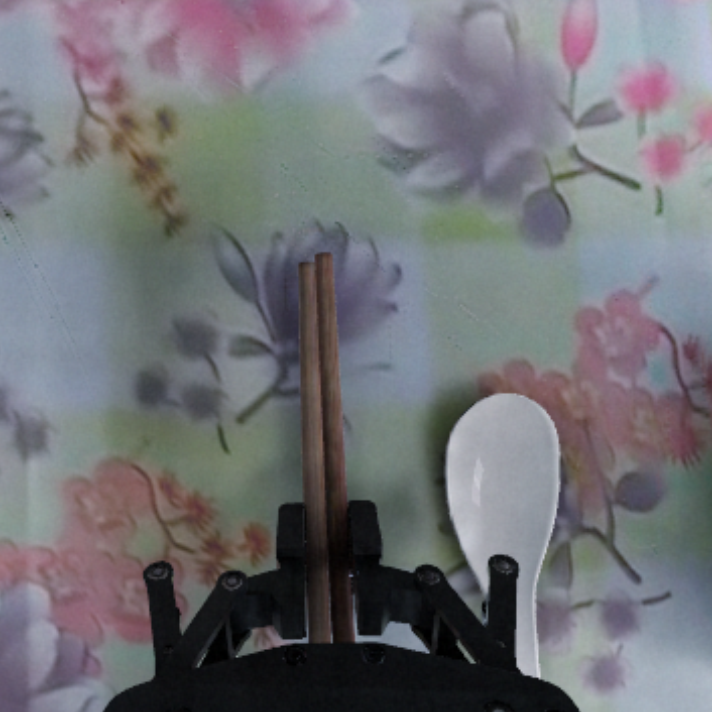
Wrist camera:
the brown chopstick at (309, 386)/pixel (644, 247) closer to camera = The brown chopstick at (309, 386).
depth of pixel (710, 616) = 220 mm.
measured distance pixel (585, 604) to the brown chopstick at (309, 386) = 130 mm.
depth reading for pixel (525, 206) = 232 mm.
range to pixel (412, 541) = 212 mm.
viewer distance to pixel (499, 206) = 231 mm.
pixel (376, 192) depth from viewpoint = 227 mm.
